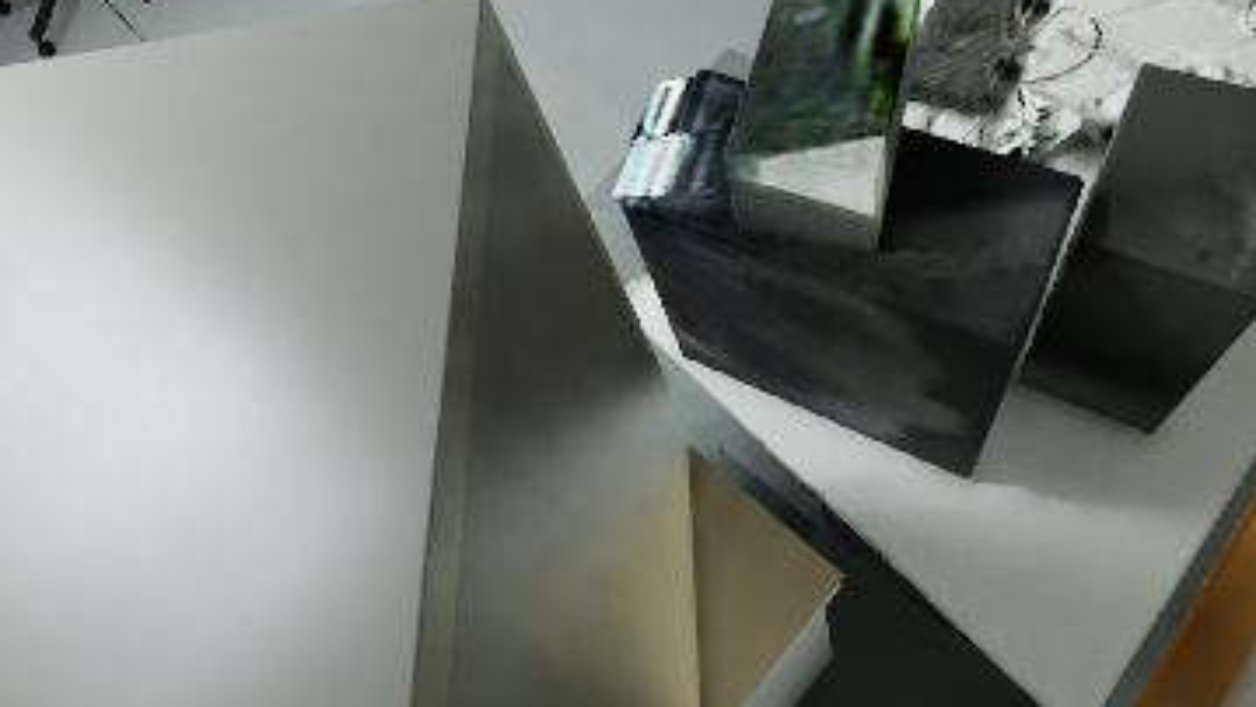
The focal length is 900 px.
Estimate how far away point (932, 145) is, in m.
0.86
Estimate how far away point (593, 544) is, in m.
0.54
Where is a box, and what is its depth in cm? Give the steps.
Position in the image: (788, 148)
Edges: (745, 83), (902, 116)
Size in the image = √((902 - 745)² + (116 - 83)²) = 160 px
Actual size ≈ 13.6 cm
Depth = focal length · actual size / size in the image = 900 · 13.6 / 160 = 76.5 cm
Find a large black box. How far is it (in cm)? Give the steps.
Position in the image: (942, 327)
Edges: (619, 178), (1031, 331)
Size in the image = √((1031 - 619)² + (331 - 178)²) = 439 px
Actual size ≈ 40.7 cm
Depth = focal length · actual size / size in the image = 900 · 40.7 / 439 = 83.4 cm
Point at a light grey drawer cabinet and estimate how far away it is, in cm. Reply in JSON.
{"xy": [362, 617], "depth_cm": 30.7}
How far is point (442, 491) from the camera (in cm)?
33.2
